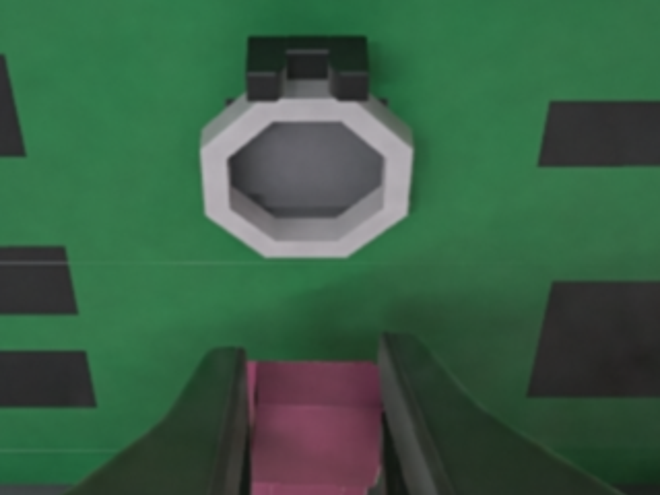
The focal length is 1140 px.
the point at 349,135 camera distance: 16.8 centimetres
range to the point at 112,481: 11.2 centimetres
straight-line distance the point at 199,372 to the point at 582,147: 6.4 centimetres
